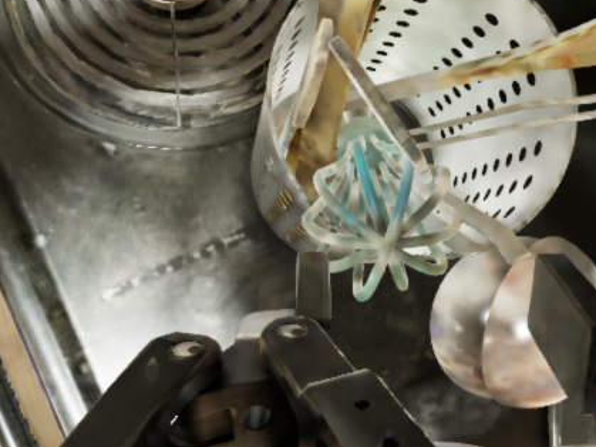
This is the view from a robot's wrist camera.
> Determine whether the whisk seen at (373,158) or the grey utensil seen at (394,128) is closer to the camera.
grey utensil
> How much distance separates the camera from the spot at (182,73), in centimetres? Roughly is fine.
46
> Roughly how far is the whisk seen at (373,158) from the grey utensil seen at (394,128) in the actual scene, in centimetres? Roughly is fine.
12
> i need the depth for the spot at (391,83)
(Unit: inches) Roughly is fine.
13
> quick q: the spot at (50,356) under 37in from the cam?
yep
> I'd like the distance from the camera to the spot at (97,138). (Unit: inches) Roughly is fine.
16
